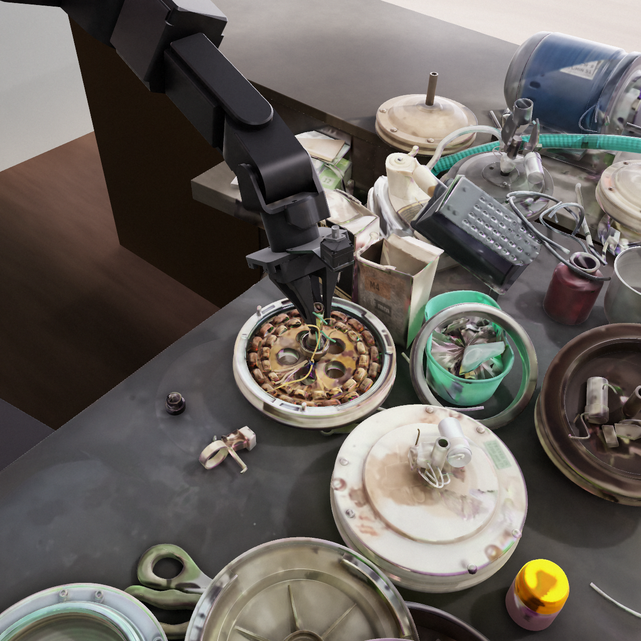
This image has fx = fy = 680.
### camera to pixel [551, 636] distance pls
Tell me briefly.
The depth of pixel [551, 636] is 65.5 cm.

### is the white fan motor at [429, 488] behind the translucent packet at [474, 359] depth-wise
True or false?
False

### In the actual world, pixel [469, 451] is how far from the green plastic bowl at [450, 388]? Use a full sentence.
The vector from pixel [469, 451] to the green plastic bowl at [450, 388] has a length of 15.8 cm.

### Judge whether the grey metal ring at [425, 399] lies more than 40 cm away from the camera. True or false?
True

### In this picture, how far from the camera is the dark grey box at [476, 222]? Use a full sentence.
The image puts the dark grey box at [476, 222] at a depth of 91.7 cm.

### Seen from the camera, which is farther off, the green plastic bowl at [450, 388] or pixel [469, 451]? Use a full sentence.
Looking at the green plastic bowl at [450, 388] and pixel [469, 451], the one further back is the green plastic bowl at [450, 388].

